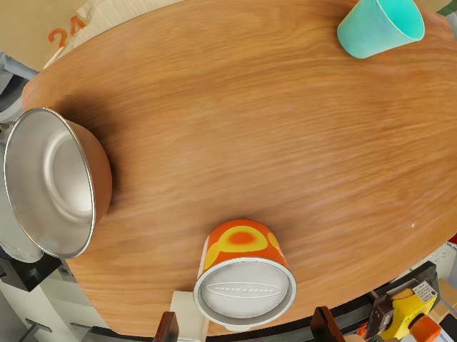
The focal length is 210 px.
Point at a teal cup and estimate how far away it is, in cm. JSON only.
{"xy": [398, 18], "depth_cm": 8.8}
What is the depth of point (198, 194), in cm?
15.9
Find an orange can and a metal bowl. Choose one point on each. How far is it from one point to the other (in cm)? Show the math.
Orange can: at (253, 237), depth ~ 13.1 cm
Metal bowl: at (55, 197), depth ~ 15.8 cm
Offset across the image ~ 19.5 cm
Depth offset = 15.8 - 13.1 = 2.7 cm
Distance = sqrt(offset across the image**2 + depth offset**2) = sqrt(19.5**2 + 2.7**2) = 19.7 cm
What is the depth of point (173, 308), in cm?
15.1
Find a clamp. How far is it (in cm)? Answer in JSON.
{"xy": [379, 319], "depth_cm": 15.5}
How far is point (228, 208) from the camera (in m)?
0.16
